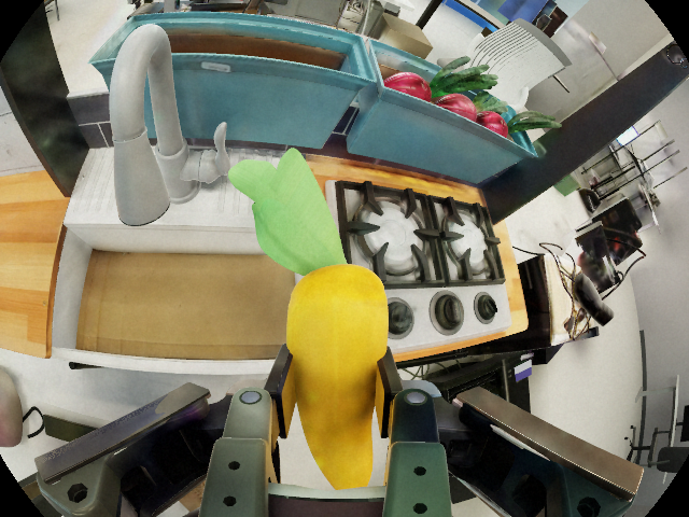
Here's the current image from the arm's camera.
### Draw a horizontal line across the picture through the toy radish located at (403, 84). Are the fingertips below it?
Yes

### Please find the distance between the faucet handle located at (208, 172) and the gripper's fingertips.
0.227 m

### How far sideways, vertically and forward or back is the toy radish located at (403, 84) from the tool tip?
Right by 0.064 m; up by 0.206 m; forward by 0.149 m

